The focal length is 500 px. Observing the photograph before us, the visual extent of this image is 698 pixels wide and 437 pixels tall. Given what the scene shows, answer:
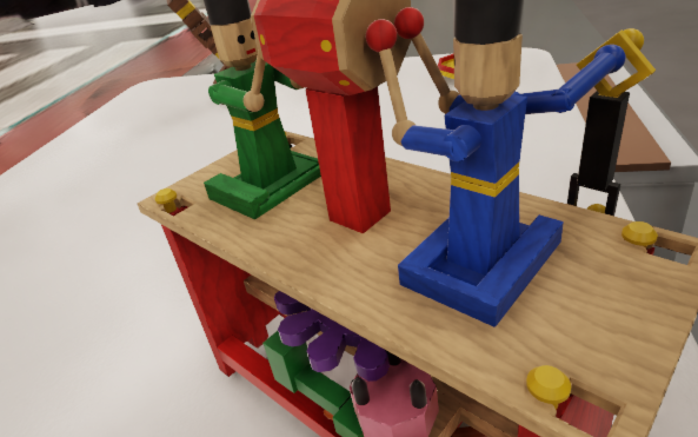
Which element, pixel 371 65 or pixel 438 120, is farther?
pixel 438 120

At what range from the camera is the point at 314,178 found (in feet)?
0.671

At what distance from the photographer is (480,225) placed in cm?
13.4

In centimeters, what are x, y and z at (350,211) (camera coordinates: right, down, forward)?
(0.0, -0.2, 16.8)

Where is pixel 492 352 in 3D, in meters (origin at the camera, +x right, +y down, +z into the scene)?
(0.035, 0.032, 0.123)

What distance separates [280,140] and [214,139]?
1.195ft

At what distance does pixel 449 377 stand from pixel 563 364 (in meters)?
0.026

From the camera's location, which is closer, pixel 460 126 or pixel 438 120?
pixel 460 126

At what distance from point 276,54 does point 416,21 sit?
0.129ft

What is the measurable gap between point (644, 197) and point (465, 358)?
42.20 inches

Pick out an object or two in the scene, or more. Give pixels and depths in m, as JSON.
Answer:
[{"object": "axle", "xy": [197, 19], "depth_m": 0.562}, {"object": "blue drummer", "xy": [477, 144], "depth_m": 0.118}, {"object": "link", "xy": [604, 149], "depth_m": 0.158}, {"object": "deck", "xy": [353, 251], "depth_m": 0.162}]

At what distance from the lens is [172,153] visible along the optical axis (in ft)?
1.705

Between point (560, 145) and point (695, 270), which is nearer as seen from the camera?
point (695, 270)

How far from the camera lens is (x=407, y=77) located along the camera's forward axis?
617 millimetres

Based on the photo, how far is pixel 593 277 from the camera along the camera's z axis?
13.9 cm

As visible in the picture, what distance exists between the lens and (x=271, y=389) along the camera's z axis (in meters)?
0.225

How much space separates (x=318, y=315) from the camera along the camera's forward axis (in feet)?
0.624

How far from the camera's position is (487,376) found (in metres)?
0.117
